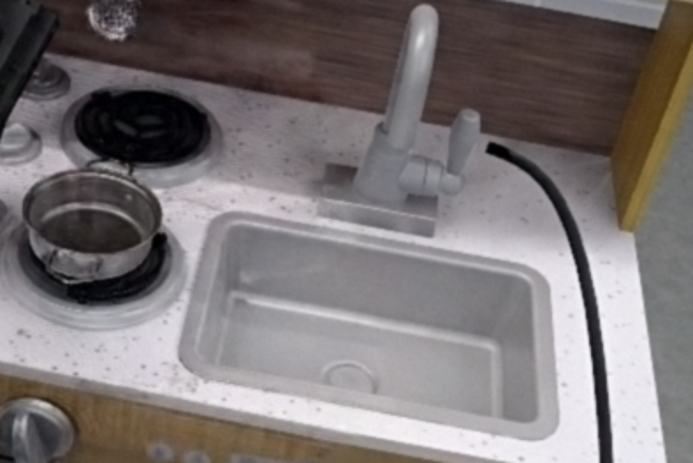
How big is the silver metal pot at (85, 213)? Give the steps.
Actual span ≈ 9.8 cm
Edges: (31, 244), (157, 198)
Span in the image = sqrt((157 - 31)^2 + (244 - 198)^2) = 134 px
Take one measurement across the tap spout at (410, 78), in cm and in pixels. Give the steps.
Actual span ≈ 10.1 cm
Edges: (395, 147), (428, 5)
Span in the image = sqrt((428 - 395)^2 + (147 - 5)^2) = 146 px
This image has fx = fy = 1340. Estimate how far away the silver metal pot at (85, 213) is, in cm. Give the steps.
Distance = focal length * actual span / span in the image = 1340 * 9.8 / 134 = 98.0 cm
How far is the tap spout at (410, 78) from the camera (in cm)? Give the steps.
Distance = focal length * actual span / span in the image = 1340 * 10.1 / 146 = 92.7 cm
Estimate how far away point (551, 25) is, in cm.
109.6
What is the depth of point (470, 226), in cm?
106.2
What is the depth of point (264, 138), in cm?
112.7
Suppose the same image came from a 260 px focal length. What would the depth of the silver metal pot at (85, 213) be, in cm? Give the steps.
Distance = focal length * actual span / span in the image = 260 * 9.8 / 134 = 19.0 cm
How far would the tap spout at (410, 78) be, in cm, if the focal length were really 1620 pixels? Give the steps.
Distance = focal length * actual span / span in the image = 1620 * 10.1 / 146 = 112.1 cm
